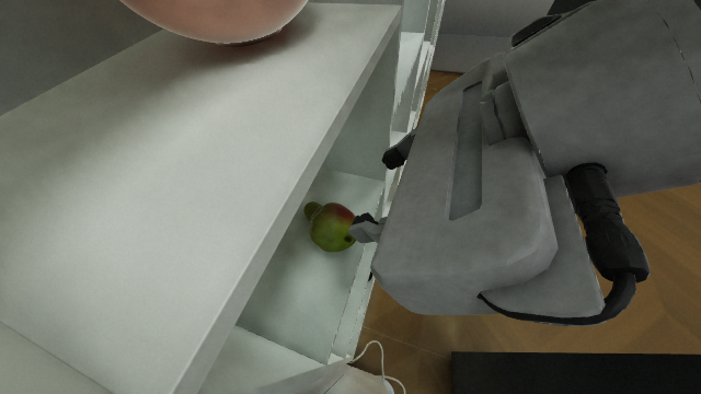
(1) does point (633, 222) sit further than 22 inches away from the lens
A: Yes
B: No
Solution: A
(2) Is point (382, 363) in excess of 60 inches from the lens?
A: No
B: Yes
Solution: A
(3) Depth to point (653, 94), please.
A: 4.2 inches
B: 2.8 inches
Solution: B
